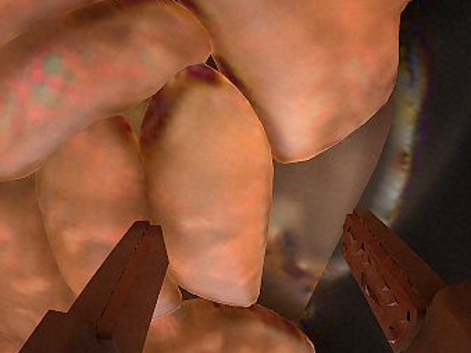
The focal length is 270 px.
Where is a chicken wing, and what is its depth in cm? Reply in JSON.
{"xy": [200, 121], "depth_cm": 5.3}
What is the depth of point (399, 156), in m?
0.07
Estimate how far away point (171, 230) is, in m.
0.07
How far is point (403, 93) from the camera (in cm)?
6.2
